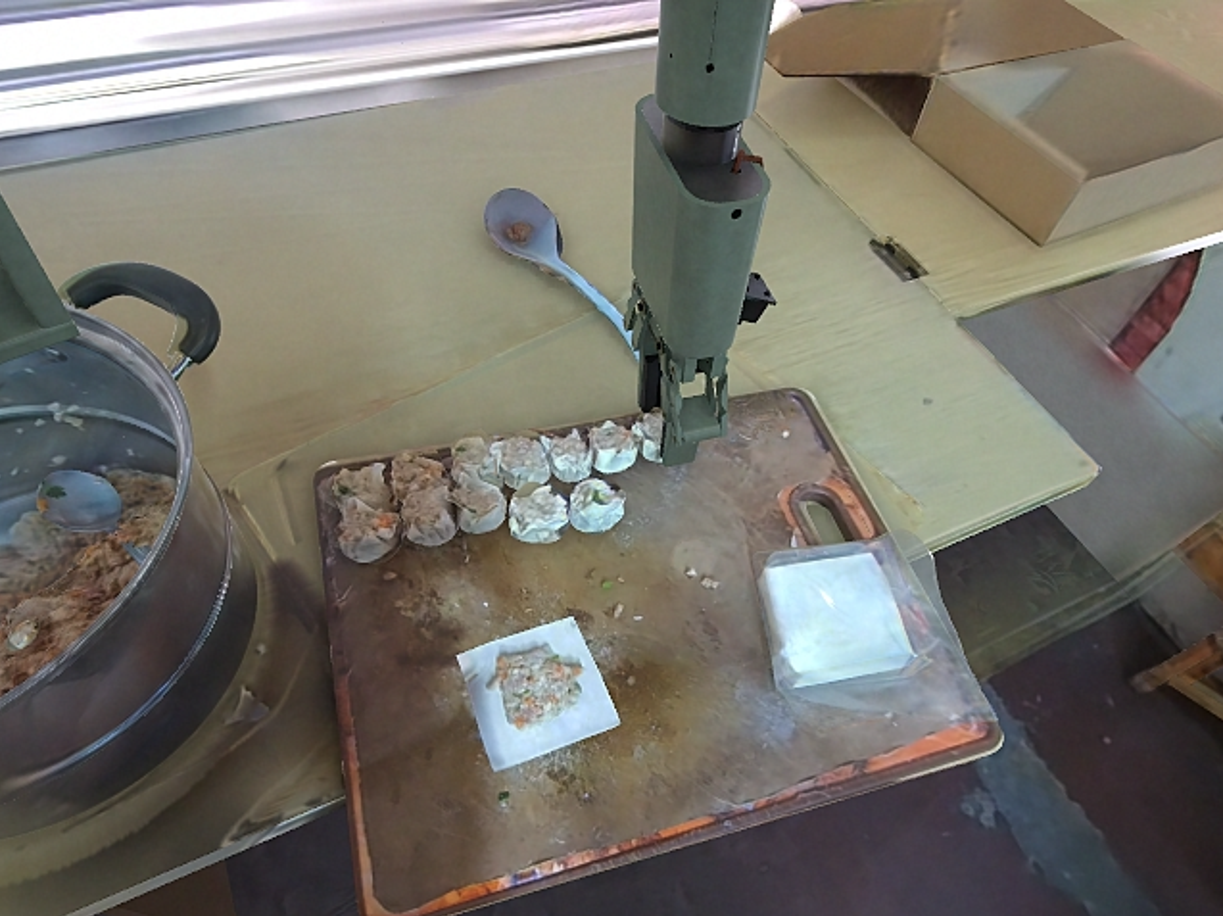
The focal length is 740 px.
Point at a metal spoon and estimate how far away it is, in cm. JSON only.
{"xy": [75, 498], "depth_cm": 47.2}
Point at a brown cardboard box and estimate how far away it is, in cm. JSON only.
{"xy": [1022, 156], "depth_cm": 71.8}
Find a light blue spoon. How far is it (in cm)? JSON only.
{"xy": [525, 221], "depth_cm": 67.2}
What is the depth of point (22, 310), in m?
0.206
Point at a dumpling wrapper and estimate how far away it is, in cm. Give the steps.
Position in the image: (563, 696)
Edges: (475, 714), (596, 667)
Size in the image = √((596 - 475)² + (714 - 667)²) = 130 px
Physical size ≈ 7.5 cm
Distance = focal length · physical size / size in the image = 740 · 7.5 / 130 = 42.7 cm
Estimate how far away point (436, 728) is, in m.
0.412
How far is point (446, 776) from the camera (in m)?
0.399
